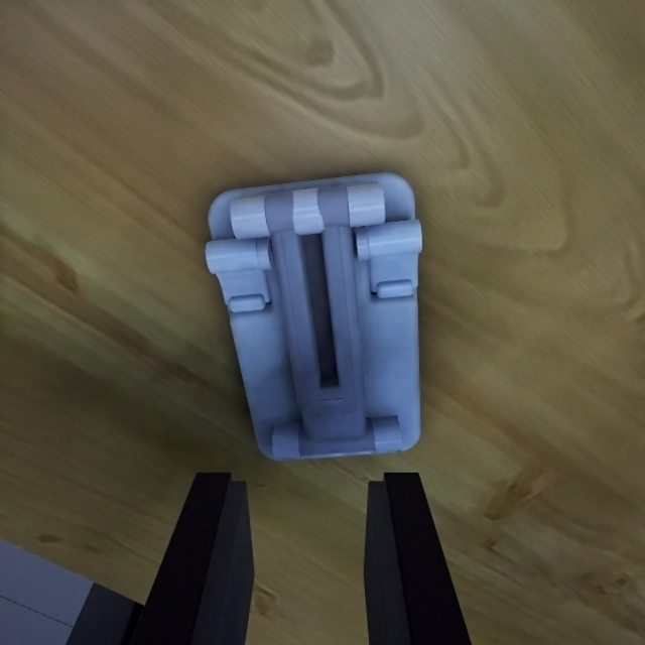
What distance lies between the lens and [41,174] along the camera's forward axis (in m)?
0.155

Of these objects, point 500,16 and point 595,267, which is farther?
point 595,267

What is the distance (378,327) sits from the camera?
16.3 cm

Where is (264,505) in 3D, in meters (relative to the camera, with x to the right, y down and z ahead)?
(-0.027, 0.085, 0.224)

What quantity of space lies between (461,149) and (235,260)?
0.079 m

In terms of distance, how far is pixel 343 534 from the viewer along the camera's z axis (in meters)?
0.233

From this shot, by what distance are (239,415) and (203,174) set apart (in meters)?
0.097

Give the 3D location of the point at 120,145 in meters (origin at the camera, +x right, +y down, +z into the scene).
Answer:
(-0.063, -0.055, 0.150)

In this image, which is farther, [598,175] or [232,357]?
[232,357]

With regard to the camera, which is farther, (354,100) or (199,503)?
(354,100)

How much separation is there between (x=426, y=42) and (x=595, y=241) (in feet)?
0.284

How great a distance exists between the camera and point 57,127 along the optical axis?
5.83 inches

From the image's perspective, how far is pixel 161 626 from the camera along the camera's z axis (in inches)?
2.54

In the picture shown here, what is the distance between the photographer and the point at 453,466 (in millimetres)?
213

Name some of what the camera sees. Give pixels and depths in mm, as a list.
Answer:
- phone stand (306, 279): 152 mm

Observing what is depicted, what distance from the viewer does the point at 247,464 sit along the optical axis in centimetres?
21.2

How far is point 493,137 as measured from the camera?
14.9cm

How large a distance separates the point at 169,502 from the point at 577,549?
7.88 inches
